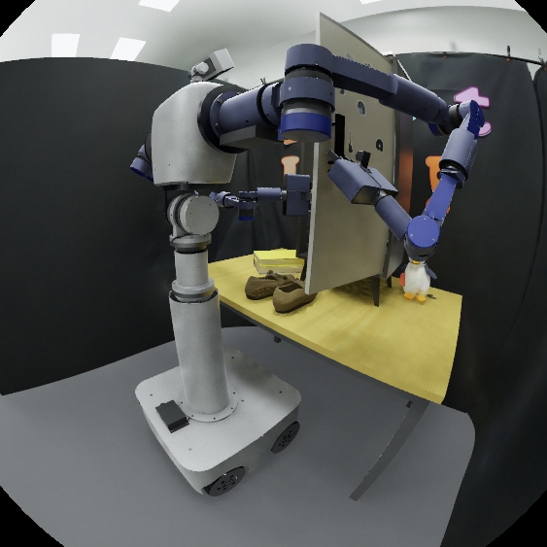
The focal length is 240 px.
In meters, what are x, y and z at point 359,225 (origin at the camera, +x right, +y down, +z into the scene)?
(0.252, -0.137, 0.670)

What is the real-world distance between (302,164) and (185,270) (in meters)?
0.62

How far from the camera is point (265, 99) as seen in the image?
340 mm

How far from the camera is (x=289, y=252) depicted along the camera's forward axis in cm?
131.2

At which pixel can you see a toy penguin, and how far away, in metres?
(412,281), 0.914 metres

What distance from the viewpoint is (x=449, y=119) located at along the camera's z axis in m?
0.37

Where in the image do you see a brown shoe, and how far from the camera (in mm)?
[290,294], 788 mm

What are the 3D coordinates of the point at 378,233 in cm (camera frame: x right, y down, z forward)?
(34.2, -12.7, 73.9)

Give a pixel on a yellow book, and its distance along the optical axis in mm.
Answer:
(264, 259), 1161 mm

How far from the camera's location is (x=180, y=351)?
74.1 centimetres

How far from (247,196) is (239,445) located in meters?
0.86

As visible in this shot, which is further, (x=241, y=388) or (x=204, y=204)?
(x=241, y=388)

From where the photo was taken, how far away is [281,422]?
0.84m

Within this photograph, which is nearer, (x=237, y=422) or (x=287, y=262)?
(x=237, y=422)

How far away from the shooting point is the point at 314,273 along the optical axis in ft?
2.02

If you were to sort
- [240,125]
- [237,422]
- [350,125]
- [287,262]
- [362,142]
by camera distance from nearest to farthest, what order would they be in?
[240,125]
[350,125]
[362,142]
[237,422]
[287,262]

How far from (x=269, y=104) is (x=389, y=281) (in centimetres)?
95.0

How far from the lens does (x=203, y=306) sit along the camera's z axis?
2.256 feet

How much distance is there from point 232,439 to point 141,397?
17.24 inches

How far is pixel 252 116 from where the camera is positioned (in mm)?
373
